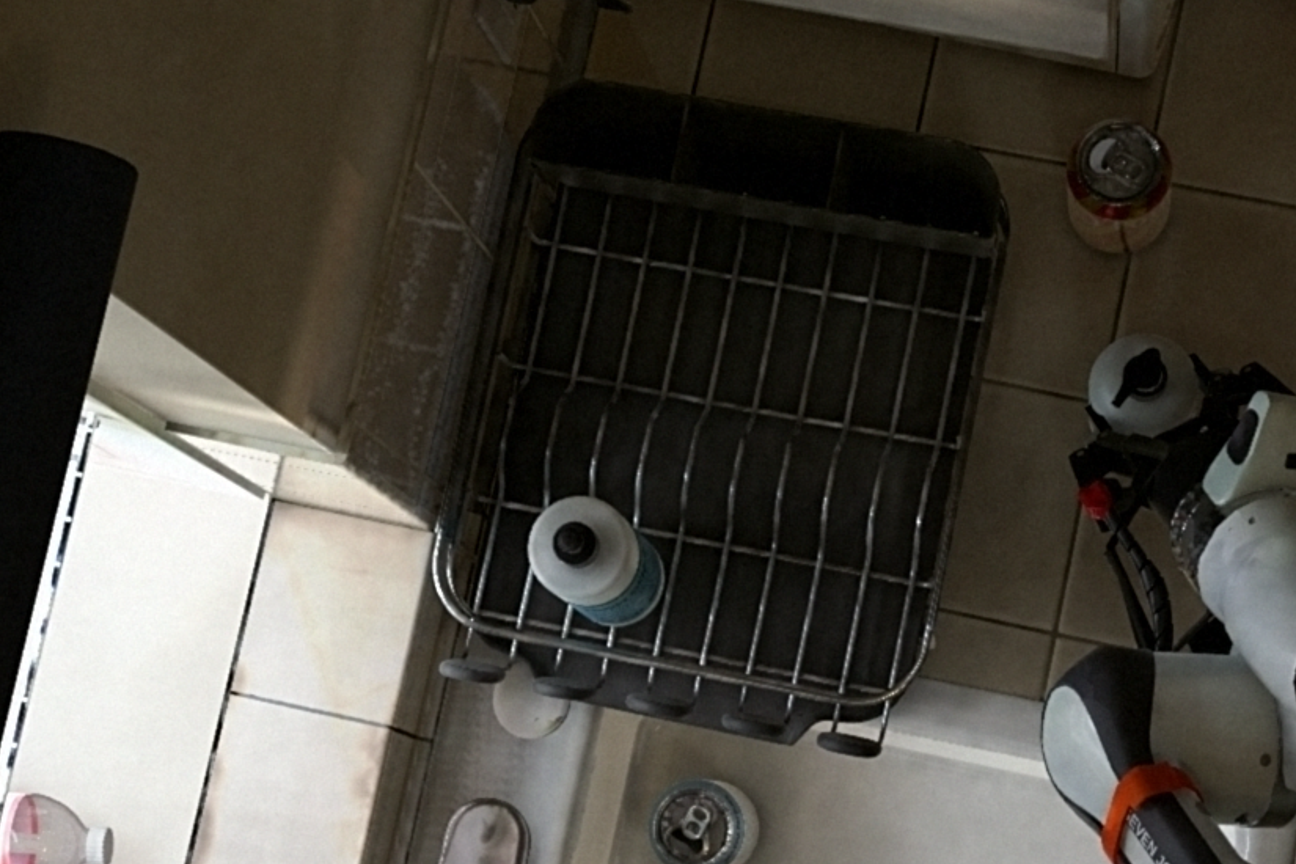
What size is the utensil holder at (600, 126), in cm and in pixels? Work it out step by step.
Physical size ≈ 30.3 cm
Opposite edges: (531, 122), (1000, 203)
Size in the image = √((1000 - 531)² + (203 - 122)²) = 476 px
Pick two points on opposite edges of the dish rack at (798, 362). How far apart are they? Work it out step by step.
Physical size ≈ 32.6 cm
Opposite edges: (466, 388), (962, 482)
Size in the image = √((962 - 466)² + (482 - 388)²) = 505 px
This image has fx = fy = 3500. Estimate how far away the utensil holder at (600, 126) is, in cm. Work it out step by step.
Distance from the camera = focal length · physical size / size in the image = 3500 · 30.3 / 476 = 222.8 cm
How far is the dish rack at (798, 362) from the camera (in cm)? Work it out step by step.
Distance from the camera = focal length · physical size / size in the image = 3500 · 32.6 / 505 = 225.9 cm
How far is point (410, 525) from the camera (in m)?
2.250
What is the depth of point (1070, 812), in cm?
243.0
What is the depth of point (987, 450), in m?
2.293
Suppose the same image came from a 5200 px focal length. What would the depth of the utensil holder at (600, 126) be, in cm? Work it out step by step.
Distance from the camera = focal length · physical size / size in the image = 5200 · 30.3 / 476 = 331.0 cm
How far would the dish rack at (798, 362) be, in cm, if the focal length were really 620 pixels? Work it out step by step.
Distance from the camera = focal length · physical size / size in the image = 620 · 32.6 / 505 = 40.0 cm
